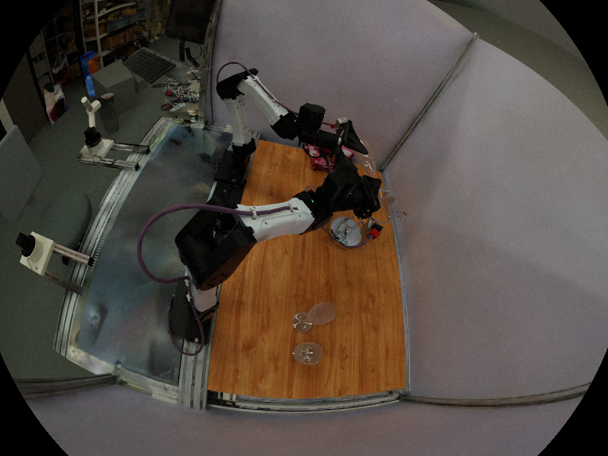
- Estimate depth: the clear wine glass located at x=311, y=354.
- 615 mm
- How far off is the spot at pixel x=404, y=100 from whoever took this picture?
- 871 mm
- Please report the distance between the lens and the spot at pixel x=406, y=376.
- 695 mm
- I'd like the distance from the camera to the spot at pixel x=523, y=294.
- 375 mm
